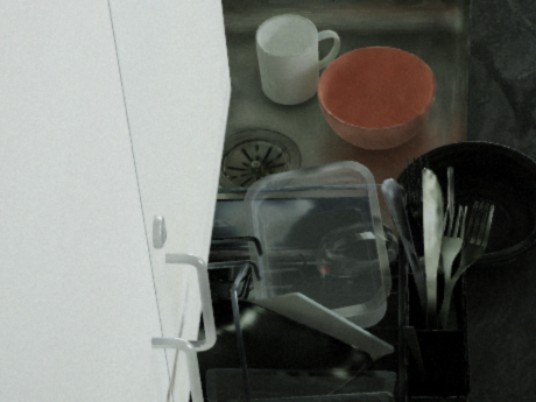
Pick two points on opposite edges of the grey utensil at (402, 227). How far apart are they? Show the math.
True size ≈ 13.2 cm
Edge pixels: (387, 179), (426, 301)
Size in the image = sqrt((426 - 387)^2 + (301 - 179)^2) = 128 px
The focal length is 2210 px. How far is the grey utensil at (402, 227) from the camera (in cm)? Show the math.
Depth = focal length * true size / size in the image = 2210 * 13.2 / 128 = 227.9 cm
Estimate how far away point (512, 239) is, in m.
2.462
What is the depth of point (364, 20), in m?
2.945
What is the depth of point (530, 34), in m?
2.706
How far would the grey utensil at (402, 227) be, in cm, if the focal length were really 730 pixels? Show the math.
Depth = focal length * true size / size in the image = 730 * 13.2 / 128 = 75.3 cm
